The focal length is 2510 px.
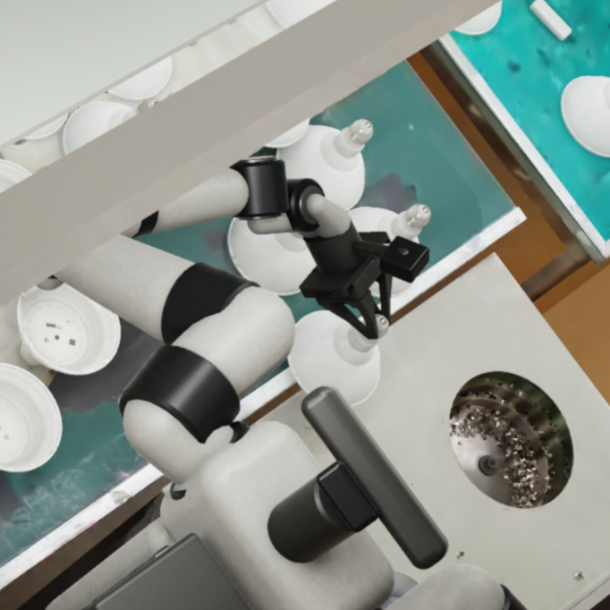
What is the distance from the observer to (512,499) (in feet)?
10.352

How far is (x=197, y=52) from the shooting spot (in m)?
2.984

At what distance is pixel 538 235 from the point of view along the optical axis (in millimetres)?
4212

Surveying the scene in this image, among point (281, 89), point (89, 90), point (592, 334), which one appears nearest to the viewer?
point (281, 89)

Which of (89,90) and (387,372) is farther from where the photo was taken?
(387,372)

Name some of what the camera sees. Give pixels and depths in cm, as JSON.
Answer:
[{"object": "white bulb", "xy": [15, 435], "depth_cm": 260.2}]

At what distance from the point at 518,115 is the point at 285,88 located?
1.587 meters

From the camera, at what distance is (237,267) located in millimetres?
2932

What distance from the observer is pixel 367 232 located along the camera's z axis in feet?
9.195

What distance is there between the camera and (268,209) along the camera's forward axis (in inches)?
104.01

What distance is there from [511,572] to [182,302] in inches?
33.88

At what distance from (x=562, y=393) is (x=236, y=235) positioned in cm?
50.4

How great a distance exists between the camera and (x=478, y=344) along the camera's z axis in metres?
3.134

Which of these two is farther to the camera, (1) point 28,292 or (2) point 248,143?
(1) point 28,292

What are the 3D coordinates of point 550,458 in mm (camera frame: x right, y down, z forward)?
(312, 195, 3185)

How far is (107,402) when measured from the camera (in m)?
2.780

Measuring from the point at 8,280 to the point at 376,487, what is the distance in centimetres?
61.0

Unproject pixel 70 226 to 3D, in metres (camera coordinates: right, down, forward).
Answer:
(-0.147, -0.049, 1.578)
